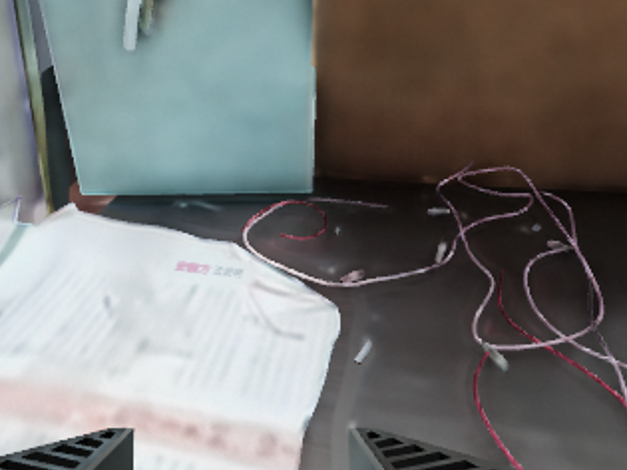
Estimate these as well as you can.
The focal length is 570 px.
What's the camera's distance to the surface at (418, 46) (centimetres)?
29.7 centimetres
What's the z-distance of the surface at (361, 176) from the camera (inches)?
14.6 inches
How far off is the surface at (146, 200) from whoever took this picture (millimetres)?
338 millimetres
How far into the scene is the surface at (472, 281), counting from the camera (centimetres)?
28.0 centimetres
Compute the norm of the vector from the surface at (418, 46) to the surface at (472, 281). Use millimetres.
122 millimetres
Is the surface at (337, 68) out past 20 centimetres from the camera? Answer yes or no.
Yes
